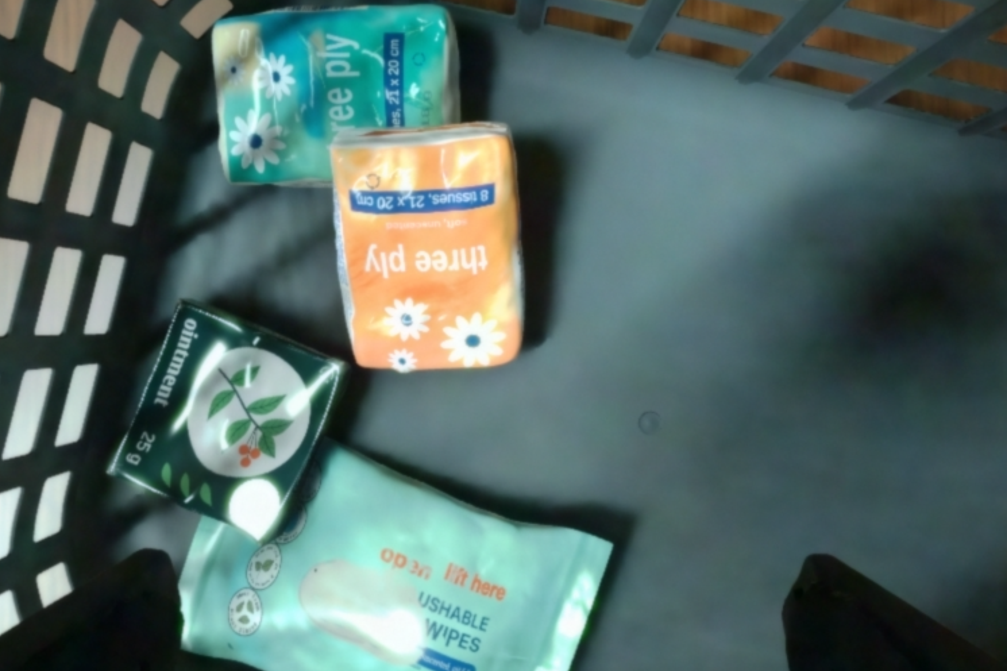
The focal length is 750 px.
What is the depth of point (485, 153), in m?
0.205
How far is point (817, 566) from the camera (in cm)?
8.3
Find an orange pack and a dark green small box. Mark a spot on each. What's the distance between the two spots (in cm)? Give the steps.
Orange pack: pixel (416, 282), depth: about 22.2 cm
Dark green small box: pixel (255, 428), depth: about 23.7 cm
Gap across the image: about 6.9 cm
Depth gap = 23.7 - 22.2 = 1.5 cm
Total distance = sqrt(gap across the image^2 + depth gap^2) = sqrt(6.9^2 + 1.5^2) = 7.1 cm
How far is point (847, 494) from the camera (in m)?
0.251
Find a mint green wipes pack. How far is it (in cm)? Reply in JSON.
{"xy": [478, 627], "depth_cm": 22.2}
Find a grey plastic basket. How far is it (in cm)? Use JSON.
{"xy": [925, 350], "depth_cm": 25.1}
